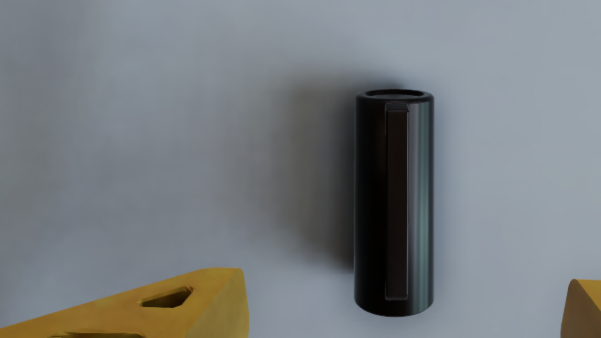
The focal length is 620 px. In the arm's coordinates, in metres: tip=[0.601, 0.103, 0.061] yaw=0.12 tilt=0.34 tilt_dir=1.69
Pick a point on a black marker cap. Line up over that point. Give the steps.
Black marker cap: at (407, 229)
Where the gripper would land: (400, 232)
Error right in the image ≈ 0.001 m
Error up in the image ≈ 0.001 m
Image right, in the arm's axes = (cos(yaw), sin(yaw)) = (cos(0.12), sin(0.12)) = (0.993, 0.120)
Image up, in the arm's axes = (-sin(yaw), cos(yaw)) = (-0.120, 0.993)
Move = error right × image right + error up × image up = 0.001 × (0.993, 0.120) + 0.001 × (-0.120, 0.993) = (0.001, 0.001) m
Goal = tip + move = (0.601, 0.103) + (0.001, 0.001) = (0.602, 0.104) m
Distance to move = √(0.001² + 0.001²) = 0.001 m
Lined up to begin with (within 0.02 m)? 0.001 < 0.02, so yes
